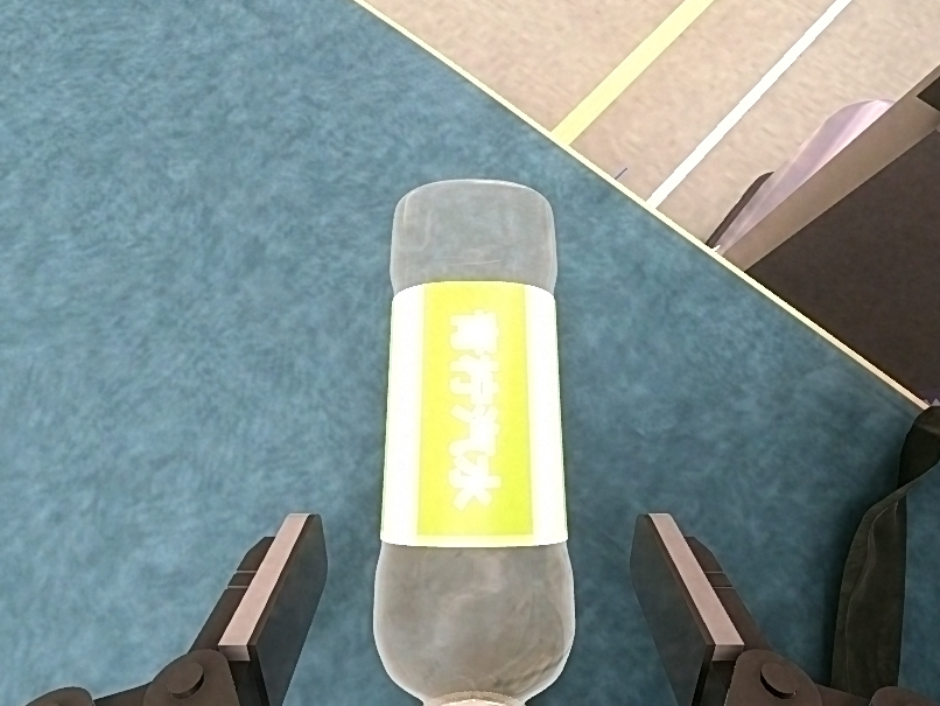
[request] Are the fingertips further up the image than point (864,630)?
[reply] Yes.
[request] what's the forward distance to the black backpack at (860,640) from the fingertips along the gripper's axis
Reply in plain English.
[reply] Around 1.5 cm forward.
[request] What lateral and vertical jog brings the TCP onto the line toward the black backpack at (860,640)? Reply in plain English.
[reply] Just 12.9 cm to the right and 6.0 cm down.
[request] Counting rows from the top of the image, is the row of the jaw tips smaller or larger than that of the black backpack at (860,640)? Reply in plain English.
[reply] The row number is smaller for the jaw tips.
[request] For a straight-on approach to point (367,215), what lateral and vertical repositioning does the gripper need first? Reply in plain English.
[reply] Shift 4.5 cm to the left and 7.0 cm up.
